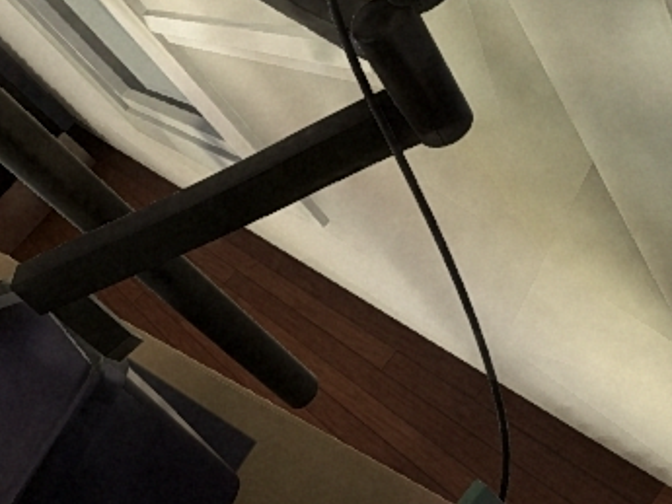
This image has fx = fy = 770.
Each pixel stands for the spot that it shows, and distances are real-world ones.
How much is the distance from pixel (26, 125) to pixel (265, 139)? Roughly 79.9 cm
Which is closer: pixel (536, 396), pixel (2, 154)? Pixel (2, 154)
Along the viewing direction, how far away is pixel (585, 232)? Roughly 68.7 cm
